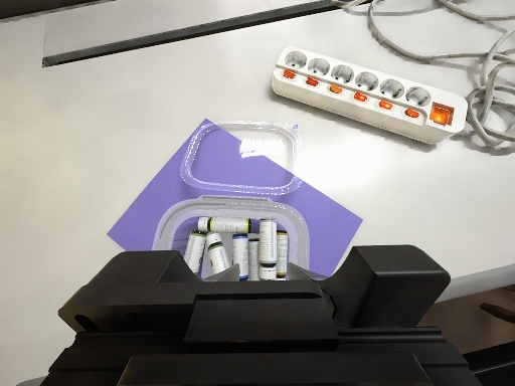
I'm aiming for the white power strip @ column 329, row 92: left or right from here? right
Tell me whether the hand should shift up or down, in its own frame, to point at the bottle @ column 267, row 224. down
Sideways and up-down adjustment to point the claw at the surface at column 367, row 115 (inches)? 7.2 inches to the right / 4.7 inches up
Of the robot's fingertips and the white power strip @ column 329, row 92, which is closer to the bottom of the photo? the robot's fingertips
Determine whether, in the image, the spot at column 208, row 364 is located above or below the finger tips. below
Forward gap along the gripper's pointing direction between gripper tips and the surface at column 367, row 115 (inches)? 8.2 inches
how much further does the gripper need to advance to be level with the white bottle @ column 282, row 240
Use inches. 2.9 inches
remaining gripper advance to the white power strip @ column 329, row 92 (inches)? 8.8 inches
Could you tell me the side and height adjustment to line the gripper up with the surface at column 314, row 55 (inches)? 3.7 inches to the right / 8.3 inches up
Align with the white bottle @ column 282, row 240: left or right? right
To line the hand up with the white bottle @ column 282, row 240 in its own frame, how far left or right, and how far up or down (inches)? 1.2 inches to the right / 1.5 inches down
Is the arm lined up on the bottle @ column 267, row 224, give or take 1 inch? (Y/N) Y
